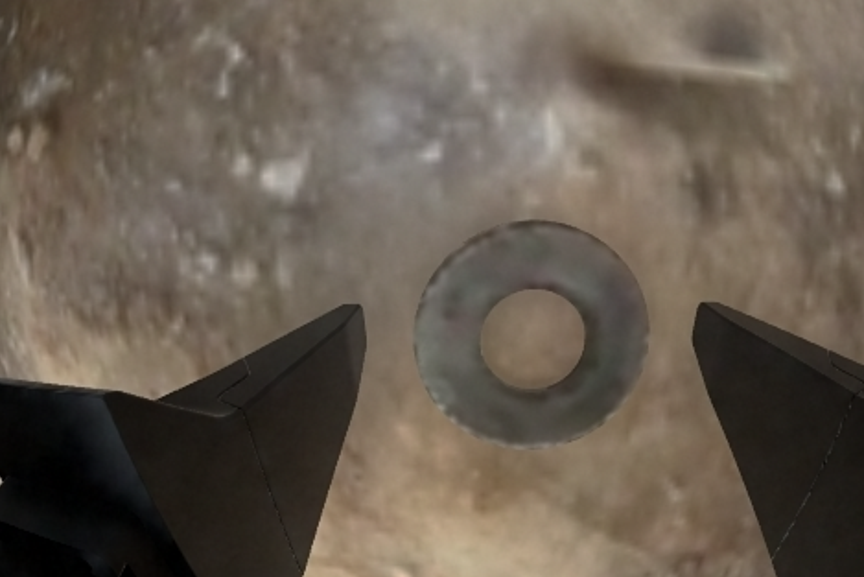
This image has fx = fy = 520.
In the photo, the point at (625, 288) is found to the right of the gripper.
In the tool frame, the up-or-down offset from the tool line to the point at (537, 220) is 2.0 centimetres up.
The gripper-frame move from the fingertips to the point at (588, 292) is 1.3 centimetres to the right, 0.5 centimetres up and 0.8 centimetres forward.
Depth-wise, along the approach, the point at (537, 220) lies in front of the fingers by 1.3 centimetres.
